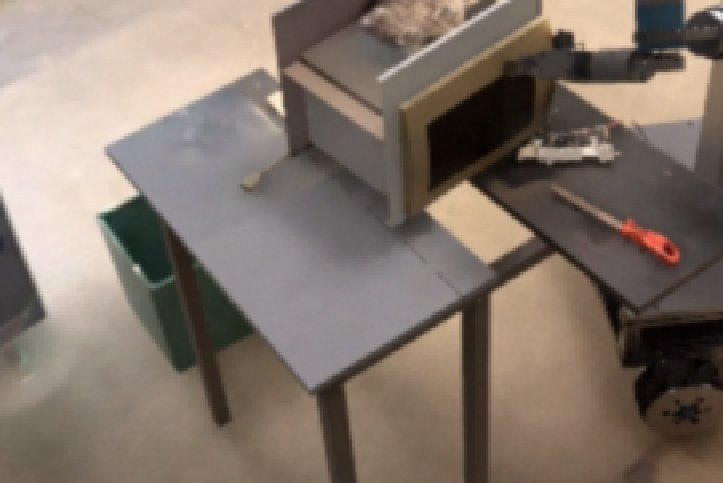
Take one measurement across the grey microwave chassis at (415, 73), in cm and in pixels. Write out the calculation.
Actual span ≈ 50.6 cm
Opposite edges: (288, 144), (541, 4)
Span in the image = √((541 − 288)² + (144 − 4)²) = 289 px
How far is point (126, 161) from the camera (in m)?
2.145
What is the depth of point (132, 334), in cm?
286.1
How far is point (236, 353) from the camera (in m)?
2.769
